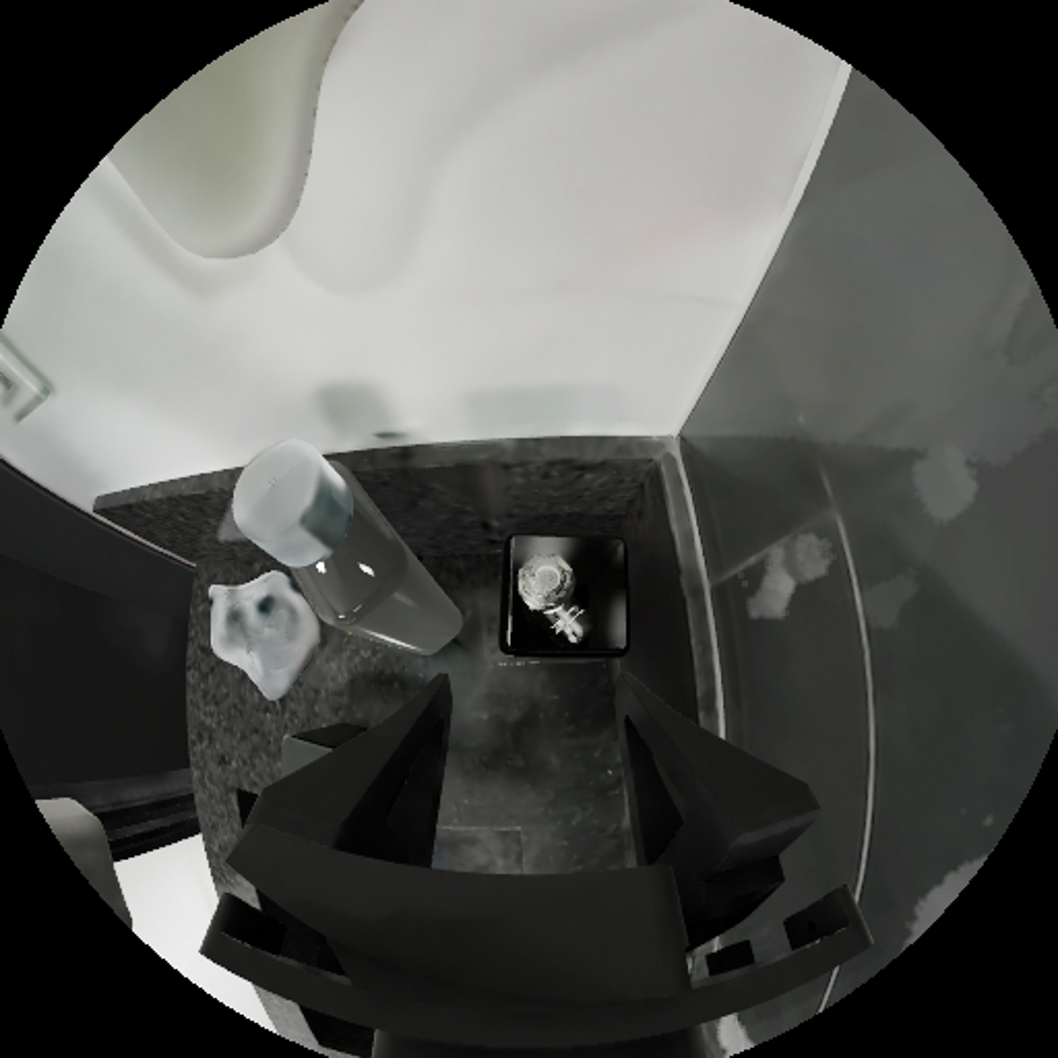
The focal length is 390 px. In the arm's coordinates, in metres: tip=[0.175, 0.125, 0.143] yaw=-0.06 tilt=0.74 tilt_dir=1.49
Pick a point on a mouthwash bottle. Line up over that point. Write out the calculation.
Mouthwash bottle: at (406, 594)
Going straight down, the gripper lands at: (526, 676)
Gap right in the picture ≈ -0.054 m
Gap up in the picture ≈ 0.037 m
Picture right, in the arm's axes = (cos(yaw), sin(yaw)) = (cos(-0.06), sin(-0.06)) = (0.998, -0.060)
Picture up, in the arm's axes = (-sin(yaw), cos(yaw)) = (0.060, 0.998)
Move = gap right · picture right + gap up · picture up = -0.054 · (0.998, -0.060) + 0.037 · (0.060, 0.998) = (-0.052, 0.040) m
New position = tip + move = (0.175, 0.125) + (-0.052, 0.040) = (0.123, 0.165) m
Length of the move = √((-0.052)² + 0.040²) = 0.066 m
Lined up to begin with (within 0.02 m)? 0.066 ≥ 0.02, so no
